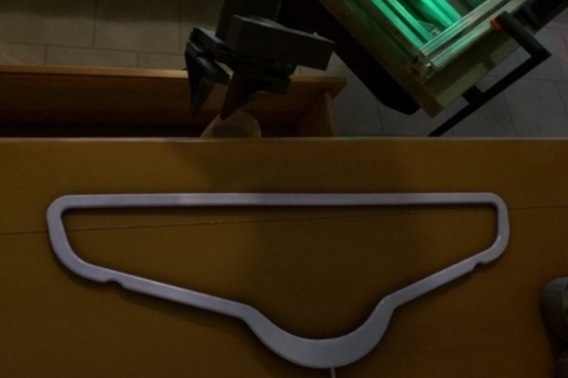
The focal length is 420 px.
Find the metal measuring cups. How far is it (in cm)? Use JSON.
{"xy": [551, 306], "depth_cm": 38.8}
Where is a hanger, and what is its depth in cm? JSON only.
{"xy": [309, 348], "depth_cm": 32.9}
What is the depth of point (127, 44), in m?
1.436
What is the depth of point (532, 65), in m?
0.614
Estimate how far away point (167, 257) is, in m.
0.347
